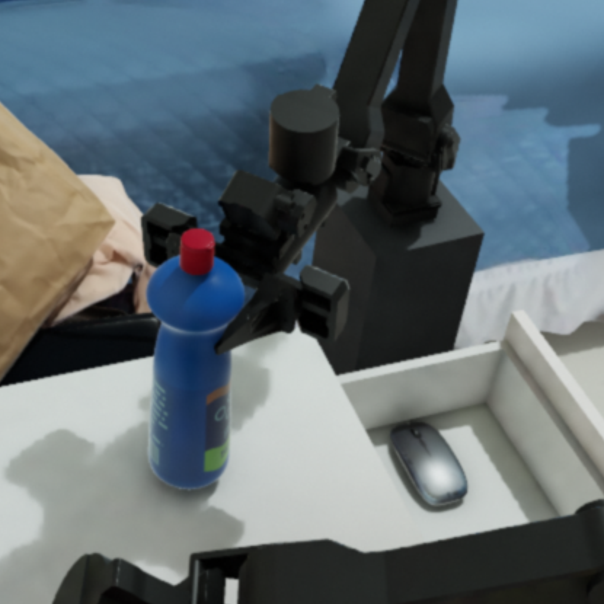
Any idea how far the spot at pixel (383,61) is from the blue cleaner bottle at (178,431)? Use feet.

About 1.2 feet

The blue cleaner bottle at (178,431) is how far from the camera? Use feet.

About 3.1 feet

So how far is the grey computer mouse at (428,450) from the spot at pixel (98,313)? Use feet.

About 1.5 feet

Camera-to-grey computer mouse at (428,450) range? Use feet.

About 4.1 feet

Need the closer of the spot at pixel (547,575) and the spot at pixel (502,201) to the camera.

The spot at pixel (547,575)

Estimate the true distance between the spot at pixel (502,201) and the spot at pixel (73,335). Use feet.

About 3.0 feet

